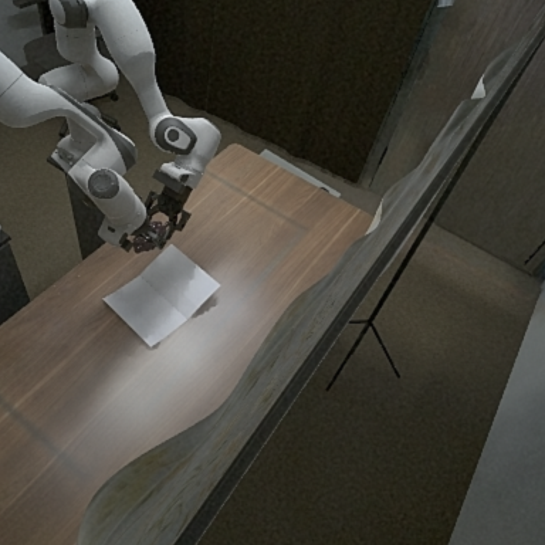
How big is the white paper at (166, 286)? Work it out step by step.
Physical span ≈ 27.3 cm
Endpoints: (129, 325), (192, 261)
Span in pixels = sqrt((192 - 129)^2 + (325 - 261)^2) = 90 px
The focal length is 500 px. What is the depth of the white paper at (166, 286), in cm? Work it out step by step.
Depth = focal length * physical span / span in pixels = 500 * 27.3 / 90 = 151.7 cm
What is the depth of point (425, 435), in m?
2.183
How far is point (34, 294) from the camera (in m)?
2.504
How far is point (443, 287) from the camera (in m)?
2.712
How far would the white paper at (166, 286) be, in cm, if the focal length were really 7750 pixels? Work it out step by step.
Depth = focal length * physical span / span in pixels = 7750 * 27.3 / 90 = 2350.8 cm
